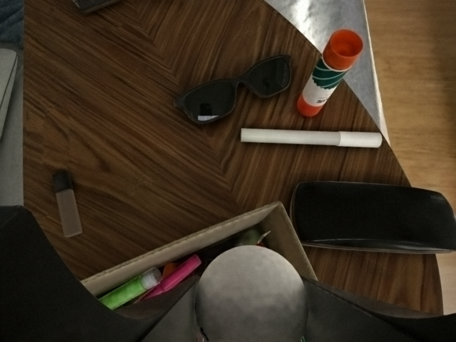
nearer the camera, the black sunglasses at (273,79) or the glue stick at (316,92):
glue stick
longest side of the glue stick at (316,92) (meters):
0.079
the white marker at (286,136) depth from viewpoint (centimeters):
30.2
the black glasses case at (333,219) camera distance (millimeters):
264
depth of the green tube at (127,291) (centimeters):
22.9
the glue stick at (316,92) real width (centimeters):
2.6
